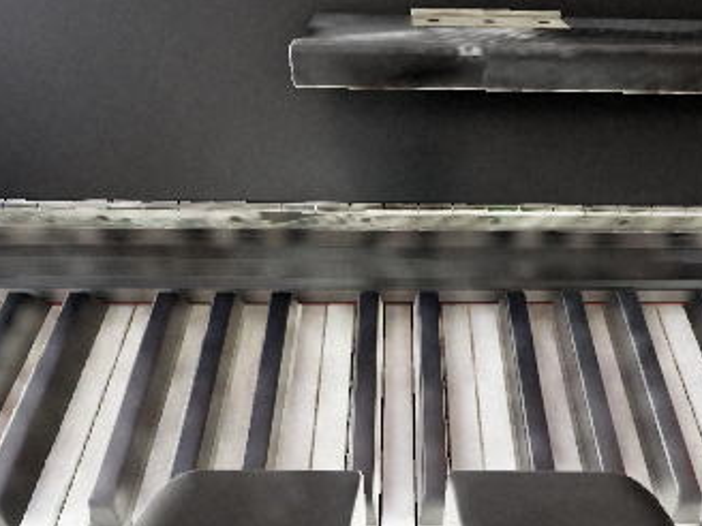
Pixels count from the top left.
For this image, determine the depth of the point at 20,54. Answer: Its depth is about 0.169 m.
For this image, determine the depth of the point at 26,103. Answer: Its depth is about 0.173 m.
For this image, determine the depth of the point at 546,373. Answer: Its depth is about 0.198 m.
